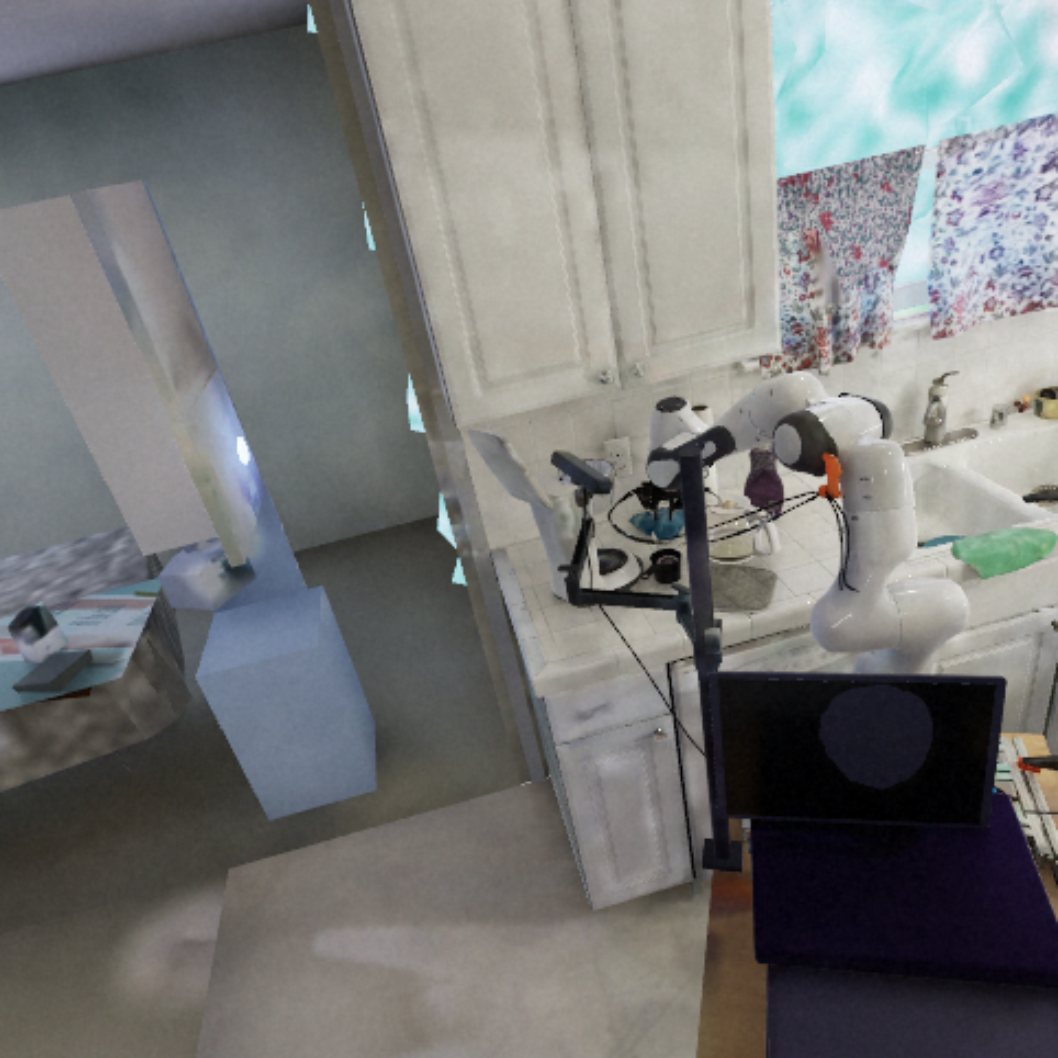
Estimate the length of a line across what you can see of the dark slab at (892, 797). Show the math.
Actual size ≈ 37.7 cm
Edge pixels: (890, 974), (895, 673)
Apparent size = √((895 − 890)² + (974 − 673)²) = 301 px
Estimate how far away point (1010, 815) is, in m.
1.133
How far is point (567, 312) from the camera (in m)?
1.667
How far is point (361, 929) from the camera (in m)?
2.328
